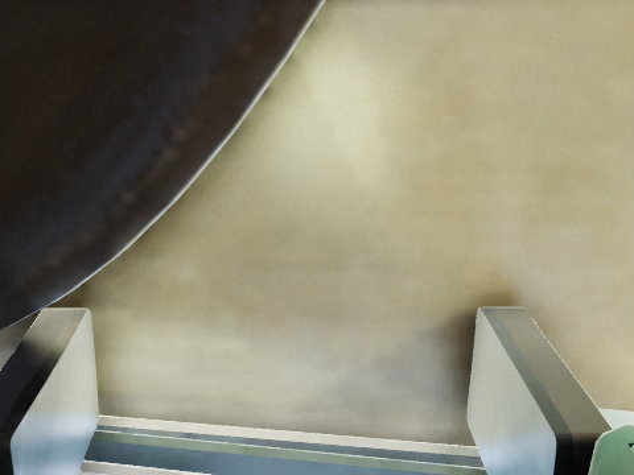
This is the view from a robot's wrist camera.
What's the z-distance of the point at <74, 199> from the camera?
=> Approx. 3.7 in
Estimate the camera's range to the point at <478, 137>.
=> Approx. 4.4 in
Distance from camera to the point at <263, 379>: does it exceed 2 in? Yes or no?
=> Yes
